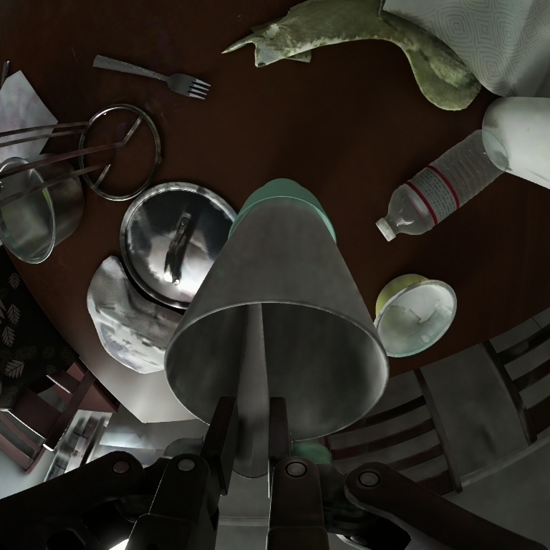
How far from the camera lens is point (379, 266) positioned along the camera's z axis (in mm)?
381

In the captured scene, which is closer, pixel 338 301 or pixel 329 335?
pixel 338 301

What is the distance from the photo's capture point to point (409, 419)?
89.6 cm

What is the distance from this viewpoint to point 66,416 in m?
0.444

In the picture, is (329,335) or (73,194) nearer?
(329,335)

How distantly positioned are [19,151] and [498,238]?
78.7 cm

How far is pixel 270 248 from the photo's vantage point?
116 mm

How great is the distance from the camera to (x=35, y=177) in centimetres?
31.1

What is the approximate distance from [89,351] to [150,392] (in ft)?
0.538

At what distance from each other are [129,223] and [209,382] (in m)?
0.305

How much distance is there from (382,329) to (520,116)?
346mm

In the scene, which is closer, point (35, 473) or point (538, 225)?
point (538, 225)

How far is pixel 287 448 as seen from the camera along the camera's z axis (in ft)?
0.236

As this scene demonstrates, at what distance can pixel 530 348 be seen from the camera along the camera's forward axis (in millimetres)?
549

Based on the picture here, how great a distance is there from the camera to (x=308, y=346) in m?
0.176

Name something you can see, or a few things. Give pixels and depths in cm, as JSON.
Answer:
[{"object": "plastic water bottle", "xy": [425, 188], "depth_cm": 27.2}, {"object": "chair", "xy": [538, 420], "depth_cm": 40.9}, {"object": "white cloth", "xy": [142, 337], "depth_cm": 40.3}, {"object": "white dish", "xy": [395, 321], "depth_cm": 39.3}]

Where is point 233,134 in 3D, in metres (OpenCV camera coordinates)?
(-0.049, -0.166, 0.300)

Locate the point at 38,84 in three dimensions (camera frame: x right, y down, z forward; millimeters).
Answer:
(-354, -286, 241)
